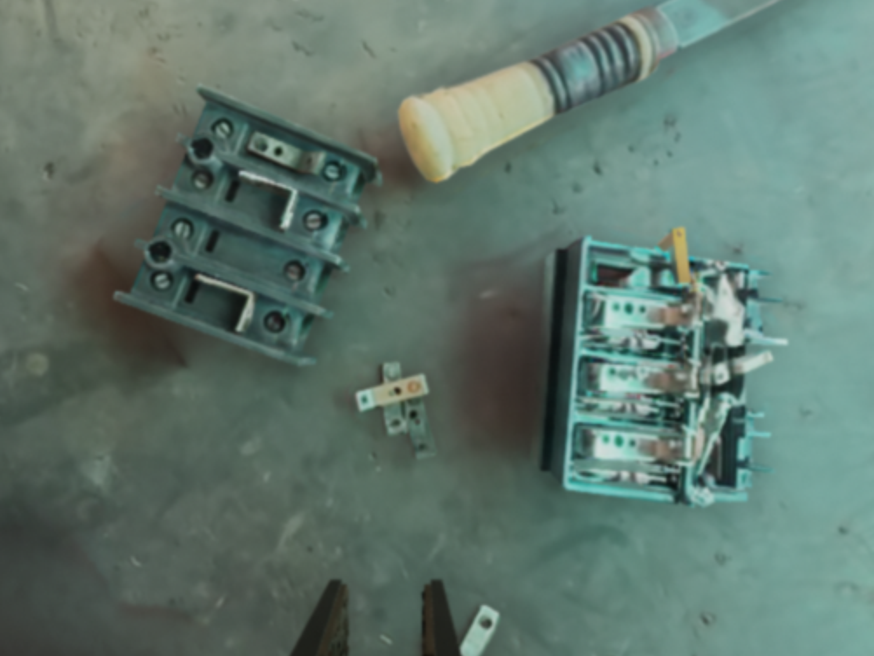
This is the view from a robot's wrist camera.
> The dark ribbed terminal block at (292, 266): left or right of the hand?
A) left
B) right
A) left
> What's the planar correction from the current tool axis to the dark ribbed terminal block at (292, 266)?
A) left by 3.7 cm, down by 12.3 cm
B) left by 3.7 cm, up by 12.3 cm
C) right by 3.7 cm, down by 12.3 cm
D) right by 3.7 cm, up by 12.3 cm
B) left by 3.7 cm, up by 12.3 cm
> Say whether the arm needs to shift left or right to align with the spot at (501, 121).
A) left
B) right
B) right
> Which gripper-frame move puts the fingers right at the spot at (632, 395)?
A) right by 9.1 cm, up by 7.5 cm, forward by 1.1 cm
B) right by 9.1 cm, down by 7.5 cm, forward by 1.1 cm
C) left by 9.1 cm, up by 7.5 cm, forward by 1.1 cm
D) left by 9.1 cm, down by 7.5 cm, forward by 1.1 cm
A) right by 9.1 cm, up by 7.5 cm, forward by 1.1 cm
